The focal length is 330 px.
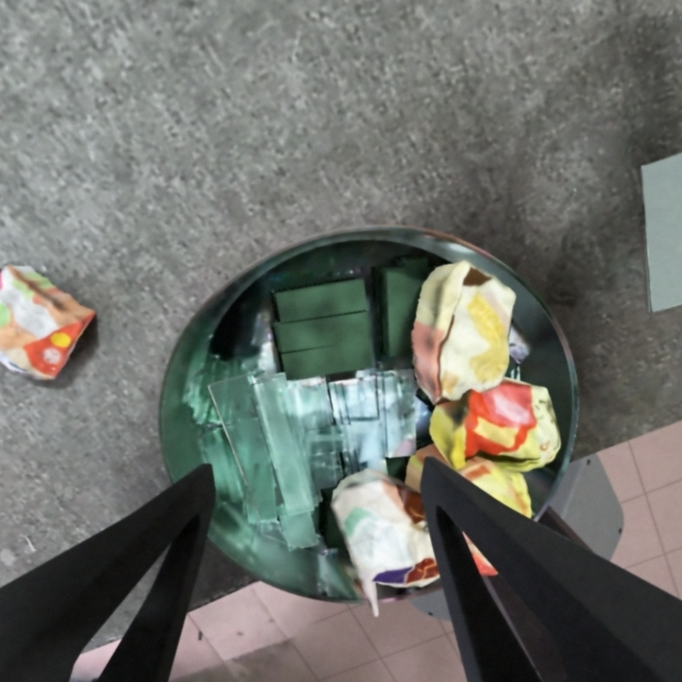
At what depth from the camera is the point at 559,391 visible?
0.19 m

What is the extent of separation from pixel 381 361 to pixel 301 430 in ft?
0.22

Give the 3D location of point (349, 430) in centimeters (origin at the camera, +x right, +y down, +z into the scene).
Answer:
(0.4, 5.6, 20.3)

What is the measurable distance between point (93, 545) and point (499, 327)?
16.8 cm

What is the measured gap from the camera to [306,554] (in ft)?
0.74

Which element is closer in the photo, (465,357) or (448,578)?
(448,578)

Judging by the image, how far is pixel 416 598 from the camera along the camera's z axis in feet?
2.32

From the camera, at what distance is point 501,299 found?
16.8 centimetres

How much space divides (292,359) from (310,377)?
1.6cm

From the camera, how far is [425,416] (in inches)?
8.91

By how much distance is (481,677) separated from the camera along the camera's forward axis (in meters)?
0.07

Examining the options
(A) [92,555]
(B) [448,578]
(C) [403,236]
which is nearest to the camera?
(A) [92,555]

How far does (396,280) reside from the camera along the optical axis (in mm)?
187

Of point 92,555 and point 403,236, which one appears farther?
point 403,236

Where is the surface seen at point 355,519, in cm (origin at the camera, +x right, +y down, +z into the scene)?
(0.8, 10.0, 18.1)

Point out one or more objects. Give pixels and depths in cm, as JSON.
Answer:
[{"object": "flat grey strip", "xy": [662, 272], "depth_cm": 23.9}]

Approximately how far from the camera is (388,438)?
201 mm
